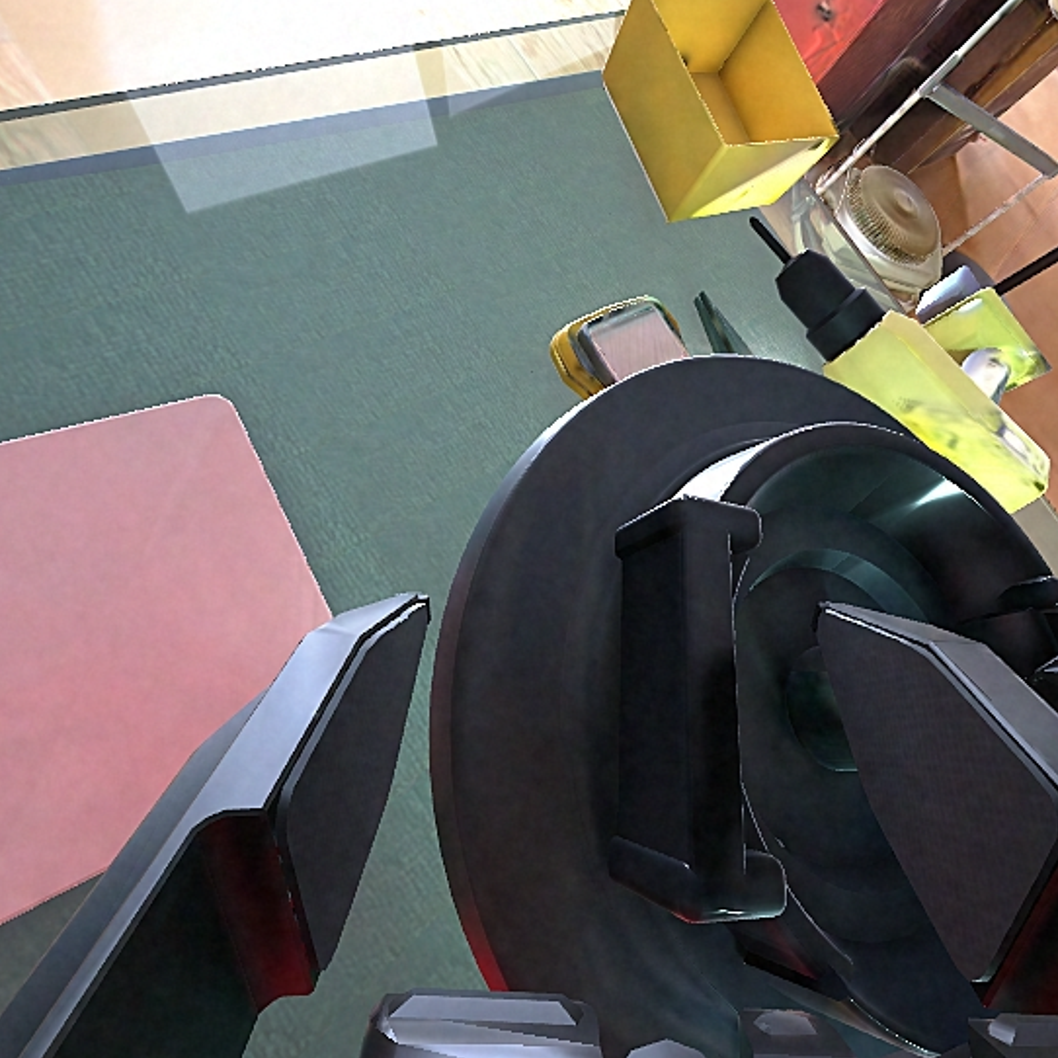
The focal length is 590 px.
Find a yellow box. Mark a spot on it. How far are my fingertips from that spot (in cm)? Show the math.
Where the fingertips would meet: pixel (628, 611), depth ≈ 10.6 cm
Yellow box: pixel (746, 112), depth ≈ 42.3 cm
Ahead = object depth - fingertip depth = 42.3 - 10.6 = 31.7 cm
Right of the fingertips ≈ 11.9 cm
Down from the fingertips ≈ -30.4 cm
Distance = sqrt(ahead^2 + right^2 + down^2) = sqrt(31.7^2 + 11.9^2 + (-30.4)^2) = 45.5 cm
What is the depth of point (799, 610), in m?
0.14
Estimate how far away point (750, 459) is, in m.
0.12
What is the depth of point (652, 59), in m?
0.34
